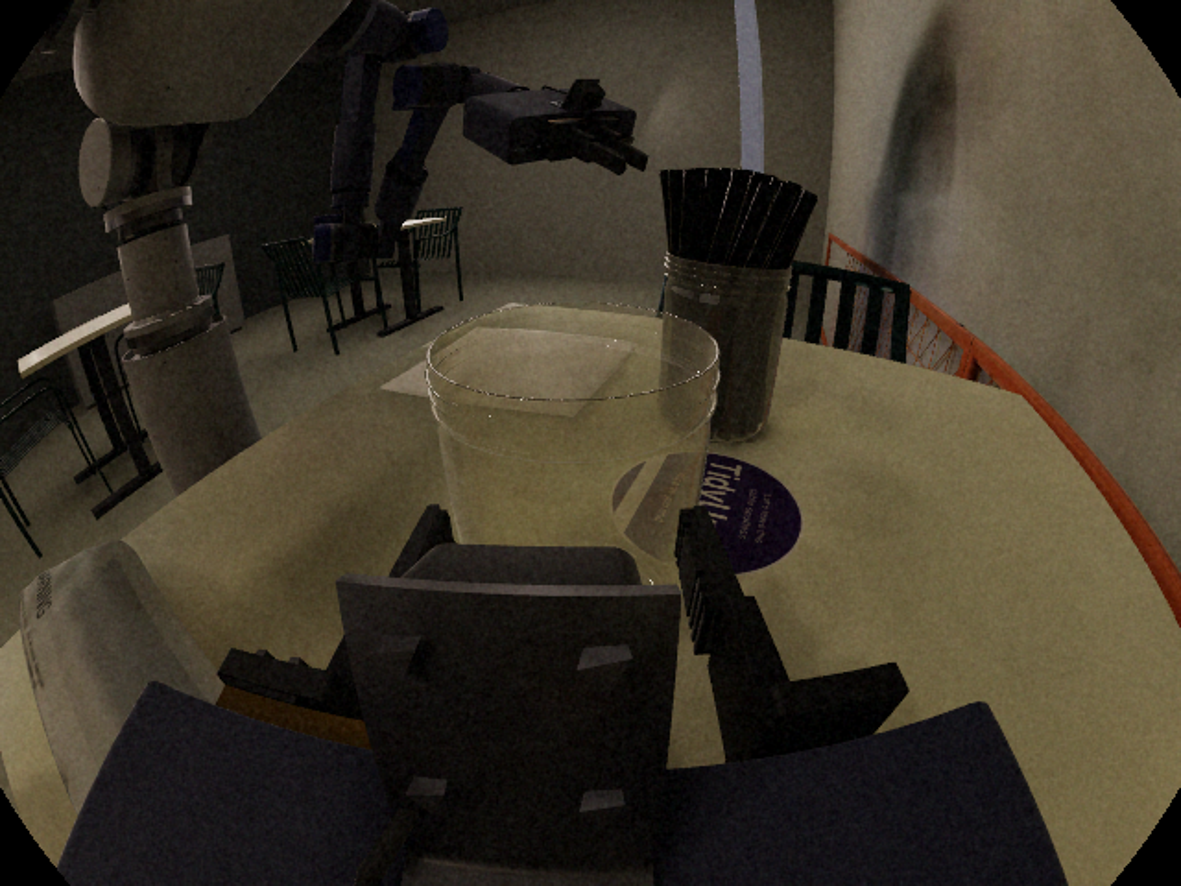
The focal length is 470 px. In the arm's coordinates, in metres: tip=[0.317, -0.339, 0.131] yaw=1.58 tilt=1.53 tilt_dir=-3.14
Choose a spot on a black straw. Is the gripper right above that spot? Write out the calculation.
Black straw: at (768, 194)
Where the gripper would land: (573, 697)
Offset right in the image ≈ 0.115 m
Offset up in the image ≈ 0.188 m
Image right, in the arm's axes = (cos(yaw), sin(yaw)) = (cos(1.58), sin(1.58)) = (-0.009, 1.000)
Image up, in the arm's axes = (-sin(yaw), cos(yaw)) = (-1.000, -0.009)
Move = offset right · image right + offset up · image up = 0.115 · (-0.009, 1.000) + 0.188 · (-1.000, -0.009) = (-0.189, 0.113) m
New position = tip + move = (0.317, -0.339) + (-0.189, 0.113) = (0.128, -0.226) m
Distance to move = √((-0.189)² + 0.113²) = 0.220 m
Lined up (within 0.02 m)? 0.220 ≥ 0.02, so no
